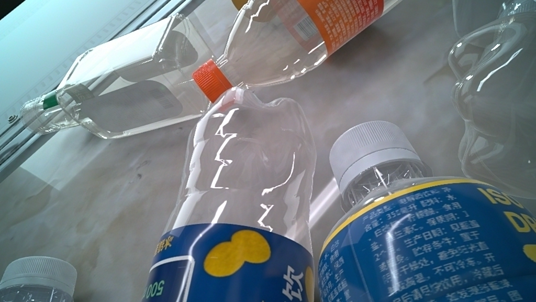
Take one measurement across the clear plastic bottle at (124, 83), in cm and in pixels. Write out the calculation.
Real span ≈ 6.8 cm
Endpoints: (108, 41), (144, 132)
Span in the image = √((144 − 108)² + (132 − 41)²) = 98 px
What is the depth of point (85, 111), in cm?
25.3
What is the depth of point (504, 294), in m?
0.069
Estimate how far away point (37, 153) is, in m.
0.328
